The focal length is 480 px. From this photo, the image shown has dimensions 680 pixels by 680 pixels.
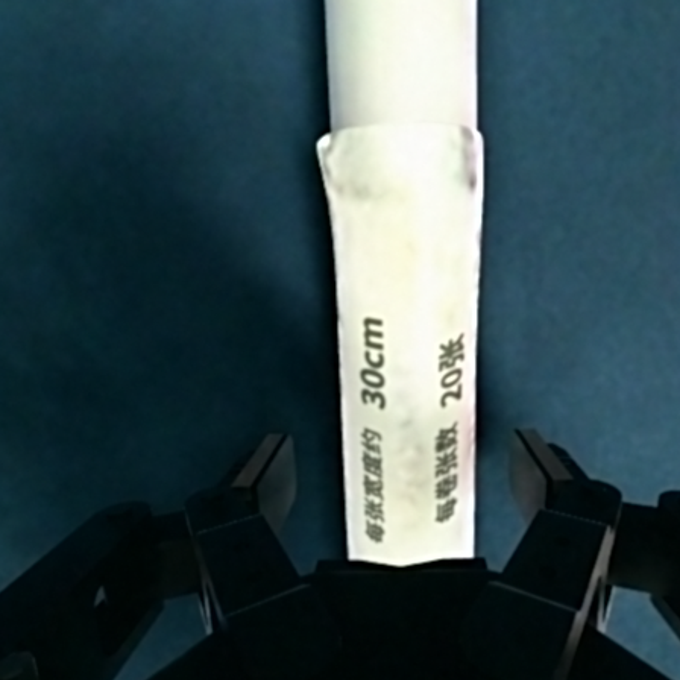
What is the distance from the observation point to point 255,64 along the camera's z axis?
0.155 m

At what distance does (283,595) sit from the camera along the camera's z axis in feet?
0.217

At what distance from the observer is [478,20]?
0.143 metres

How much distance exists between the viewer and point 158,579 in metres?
0.105

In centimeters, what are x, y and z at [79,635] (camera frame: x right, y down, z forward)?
(-4.3, 5.2, 8.5)

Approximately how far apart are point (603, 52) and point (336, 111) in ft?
0.280

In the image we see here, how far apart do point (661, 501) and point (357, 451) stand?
78mm

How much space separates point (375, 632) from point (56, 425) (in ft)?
0.529

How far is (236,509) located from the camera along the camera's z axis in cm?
10.5

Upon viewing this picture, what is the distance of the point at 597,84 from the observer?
0.141m

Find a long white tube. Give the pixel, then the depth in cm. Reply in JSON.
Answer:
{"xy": [401, 416], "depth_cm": 12.9}

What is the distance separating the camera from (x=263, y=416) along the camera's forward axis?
0.176 meters

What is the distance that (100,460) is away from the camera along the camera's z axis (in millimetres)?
188

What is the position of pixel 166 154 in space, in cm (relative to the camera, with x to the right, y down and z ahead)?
(-5.2, -5.8, 16.4)
